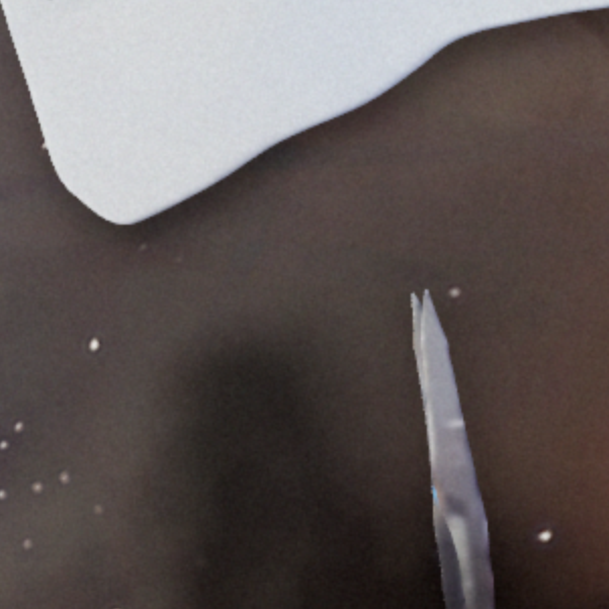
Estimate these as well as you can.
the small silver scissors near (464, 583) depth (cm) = 9.8
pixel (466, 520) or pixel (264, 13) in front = pixel (466, 520)
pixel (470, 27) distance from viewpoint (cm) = 11.7
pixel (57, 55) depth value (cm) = 12.7
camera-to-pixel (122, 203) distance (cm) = 11.6
